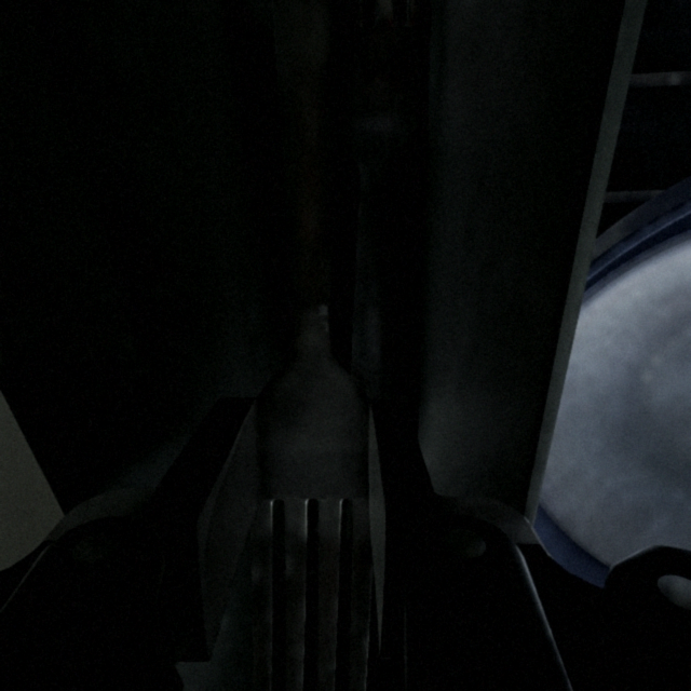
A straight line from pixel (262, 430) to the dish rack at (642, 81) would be 13.3 cm long.
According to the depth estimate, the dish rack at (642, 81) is 12.4 cm from the camera.
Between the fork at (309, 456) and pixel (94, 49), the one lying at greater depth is the fork at (309, 456).
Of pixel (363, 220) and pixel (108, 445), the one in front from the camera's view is pixel (108, 445).
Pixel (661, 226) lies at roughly 8.4 cm from the camera.
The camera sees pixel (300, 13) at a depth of 7.8 cm.
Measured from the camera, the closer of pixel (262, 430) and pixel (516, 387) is pixel (516, 387).
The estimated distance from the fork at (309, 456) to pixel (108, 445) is 3.7 cm.
